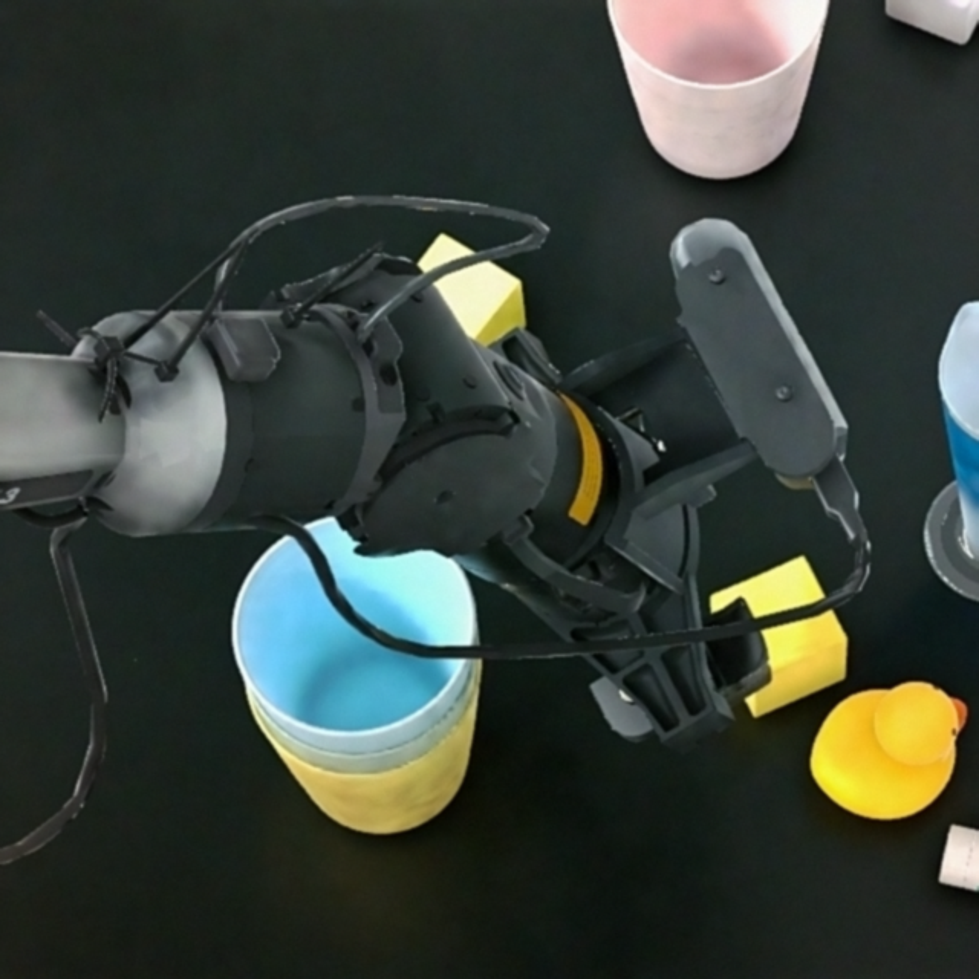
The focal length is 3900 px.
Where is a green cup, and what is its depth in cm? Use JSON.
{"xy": [346, 764], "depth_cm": 122.5}
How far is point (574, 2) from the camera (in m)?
1.450
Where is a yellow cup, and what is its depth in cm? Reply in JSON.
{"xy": [351, 799], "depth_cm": 126.1}
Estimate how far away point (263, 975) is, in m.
1.294
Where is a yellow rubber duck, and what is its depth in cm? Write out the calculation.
Location: (907, 764)
Edges: (820, 730), (952, 764)
Apparent span = √((952 − 820)² + (764 − 730)²) = 136 px
Actual span ≈ 4.5 cm
Distance from the camera = focal length × actual span / apparent span = 3900 × 4.5 / 136 = 129.0 cm
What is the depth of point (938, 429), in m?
1.365
